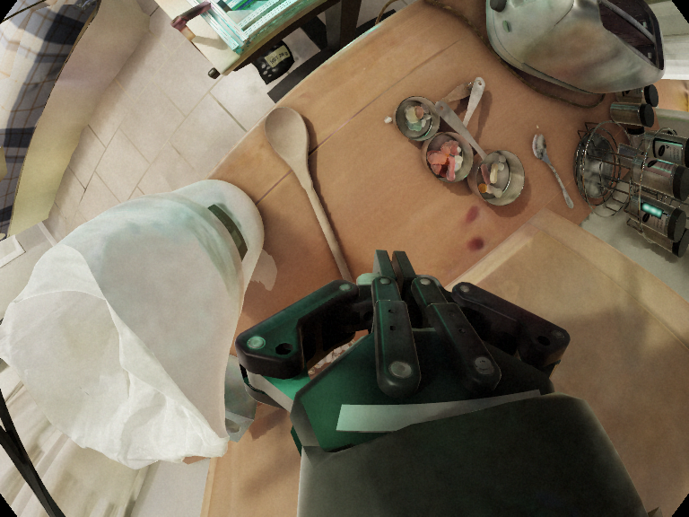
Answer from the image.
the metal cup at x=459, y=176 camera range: 37 cm
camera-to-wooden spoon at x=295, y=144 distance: 36 cm
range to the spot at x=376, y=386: 7 cm
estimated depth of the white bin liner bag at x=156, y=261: 14 cm
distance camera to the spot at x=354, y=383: 7 cm
